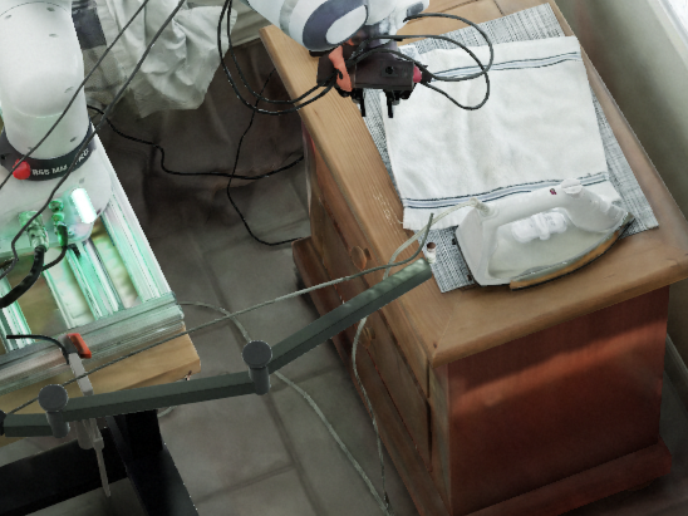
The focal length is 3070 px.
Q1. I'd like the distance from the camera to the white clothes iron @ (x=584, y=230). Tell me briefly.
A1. In camera coordinates, the white clothes iron @ (x=584, y=230) has a depth of 14.0 ft.

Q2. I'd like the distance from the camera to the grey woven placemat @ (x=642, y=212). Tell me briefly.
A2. In camera coordinates, the grey woven placemat @ (x=642, y=212) has a depth of 14.2 ft.

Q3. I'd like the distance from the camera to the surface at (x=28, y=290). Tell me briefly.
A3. In camera coordinates, the surface at (x=28, y=290) has a depth of 13.8 ft.

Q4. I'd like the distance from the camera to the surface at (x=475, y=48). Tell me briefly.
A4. In camera coordinates, the surface at (x=475, y=48) has a depth of 14.9 ft.

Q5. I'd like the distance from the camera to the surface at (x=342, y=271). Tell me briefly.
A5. In camera coordinates, the surface at (x=342, y=271) has a depth of 15.7 ft.

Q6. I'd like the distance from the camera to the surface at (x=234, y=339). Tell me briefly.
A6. In camera coordinates, the surface at (x=234, y=339) has a depth of 16.4 ft.

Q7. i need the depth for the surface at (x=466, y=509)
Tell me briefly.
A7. The camera sees the surface at (x=466, y=509) at a depth of 15.2 ft.

